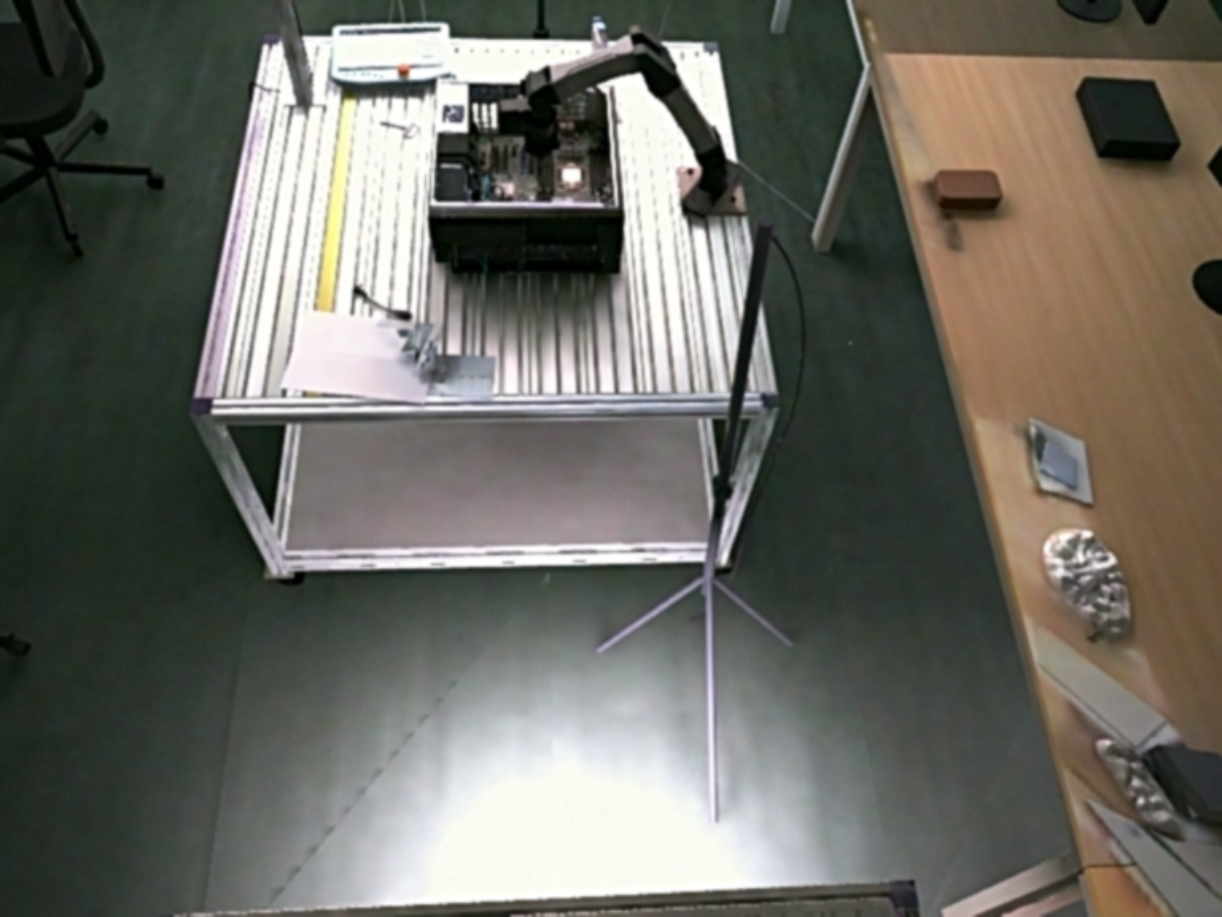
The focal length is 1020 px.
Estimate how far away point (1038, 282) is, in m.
2.450
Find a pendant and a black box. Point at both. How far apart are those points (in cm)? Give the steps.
Pendant: pixel (361, 62), depth: about 257.6 cm
Black box: pixel (1108, 112), depth: about 271.2 cm
Gap in the image plane: about 195.9 cm
Depth gap = 271.2 - 257.6 = 13.6 cm
Straight-line distance = sqrt(gap in the image plane^2 + depth gap^2) = sqrt(195.9^2 + 13.6^2) = 196.4 cm
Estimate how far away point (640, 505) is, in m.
2.765
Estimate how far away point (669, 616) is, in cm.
275.9
